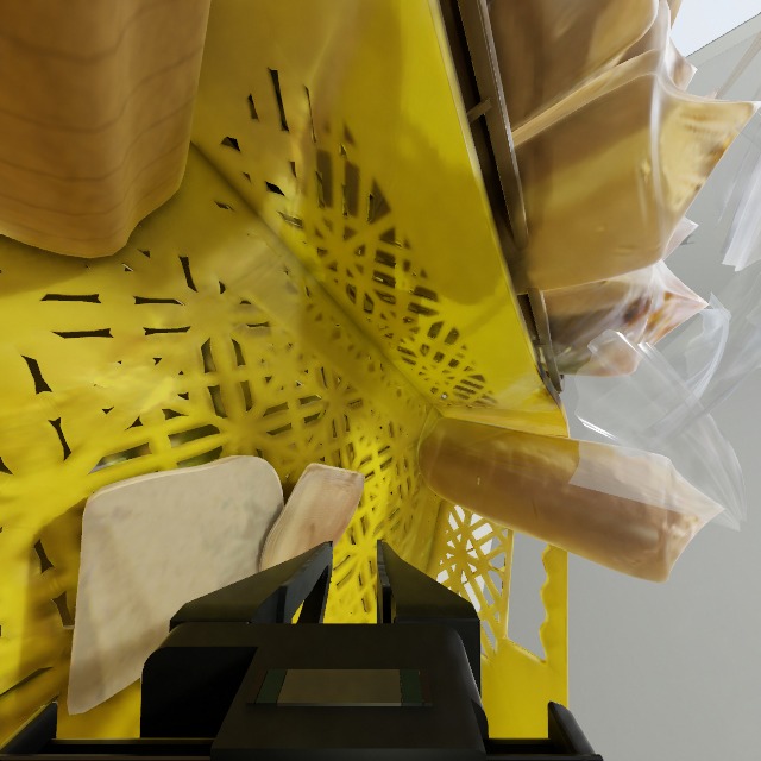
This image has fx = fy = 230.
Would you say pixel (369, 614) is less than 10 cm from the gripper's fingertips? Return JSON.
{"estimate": false}

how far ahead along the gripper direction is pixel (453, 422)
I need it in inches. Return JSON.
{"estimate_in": 8.5}

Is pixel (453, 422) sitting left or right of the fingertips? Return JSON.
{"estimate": "right"}

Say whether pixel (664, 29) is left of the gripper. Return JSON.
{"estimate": false}

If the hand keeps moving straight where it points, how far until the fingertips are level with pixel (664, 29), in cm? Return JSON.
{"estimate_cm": 0.6}

